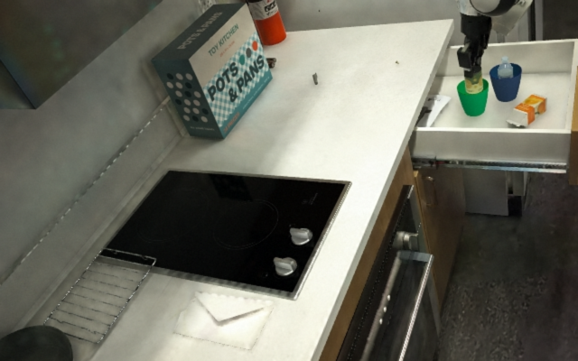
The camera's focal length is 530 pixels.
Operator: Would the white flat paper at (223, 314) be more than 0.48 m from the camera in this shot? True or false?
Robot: True.
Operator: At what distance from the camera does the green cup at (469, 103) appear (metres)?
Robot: About 1.38 m.
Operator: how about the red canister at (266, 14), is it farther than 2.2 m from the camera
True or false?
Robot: False.
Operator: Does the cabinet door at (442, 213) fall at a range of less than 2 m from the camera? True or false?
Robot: True.
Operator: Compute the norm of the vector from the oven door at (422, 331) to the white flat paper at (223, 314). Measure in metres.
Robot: About 0.69 m.
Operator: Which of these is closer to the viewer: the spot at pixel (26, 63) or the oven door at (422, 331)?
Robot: The spot at pixel (26, 63).
